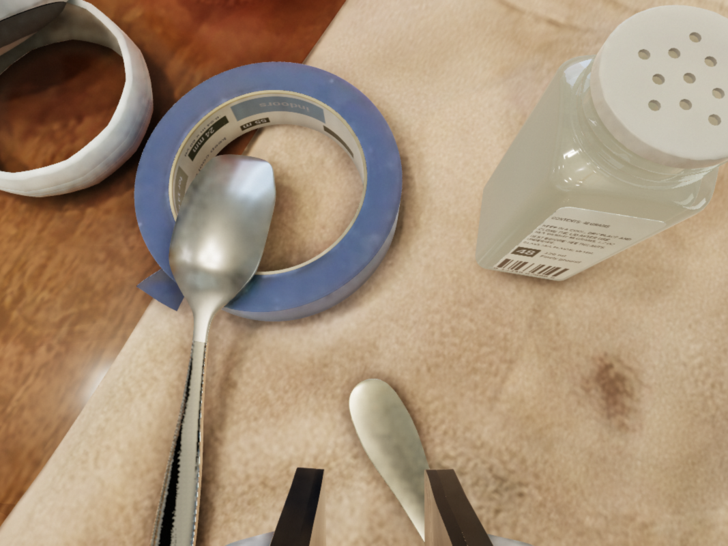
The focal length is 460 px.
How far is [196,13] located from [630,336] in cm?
25.5

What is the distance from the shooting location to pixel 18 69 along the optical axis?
0.731 ft

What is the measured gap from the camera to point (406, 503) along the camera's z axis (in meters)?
0.17

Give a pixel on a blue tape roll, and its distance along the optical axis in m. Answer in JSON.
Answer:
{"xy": [185, 138], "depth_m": 0.186}

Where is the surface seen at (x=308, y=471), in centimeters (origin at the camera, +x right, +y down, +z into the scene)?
(-1.3, 4.7, 10.9)

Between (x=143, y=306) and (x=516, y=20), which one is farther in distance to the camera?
(x=516, y=20)

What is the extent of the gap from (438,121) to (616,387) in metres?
0.14

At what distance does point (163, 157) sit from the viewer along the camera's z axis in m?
0.18

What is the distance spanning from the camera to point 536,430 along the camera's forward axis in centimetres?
18.2

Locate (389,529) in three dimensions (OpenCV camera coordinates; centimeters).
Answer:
(1.0, 9.8, 17.4)

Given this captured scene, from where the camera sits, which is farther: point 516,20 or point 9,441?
point 516,20

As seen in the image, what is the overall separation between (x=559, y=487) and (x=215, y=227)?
0.537 ft

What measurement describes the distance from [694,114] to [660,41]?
0.02 m

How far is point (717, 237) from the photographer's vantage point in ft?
0.66

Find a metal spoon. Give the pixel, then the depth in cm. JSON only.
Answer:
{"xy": [236, 221], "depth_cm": 16.6}

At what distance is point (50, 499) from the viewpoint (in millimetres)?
176

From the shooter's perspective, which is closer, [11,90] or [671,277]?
[671,277]

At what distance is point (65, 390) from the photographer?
188 mm

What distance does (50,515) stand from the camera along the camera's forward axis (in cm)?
17.5
